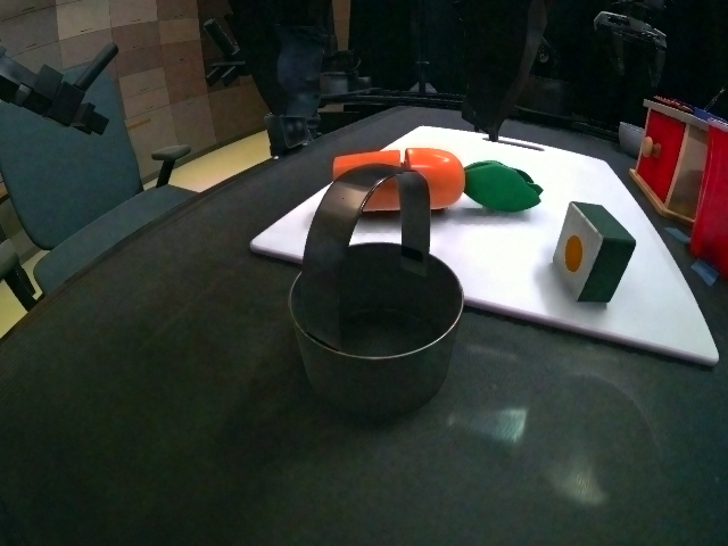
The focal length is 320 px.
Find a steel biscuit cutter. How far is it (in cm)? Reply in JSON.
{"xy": [406, 269], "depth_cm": 12.4}
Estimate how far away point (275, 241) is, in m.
0.183
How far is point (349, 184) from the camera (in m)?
0.071
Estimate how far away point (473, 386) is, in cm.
10.8
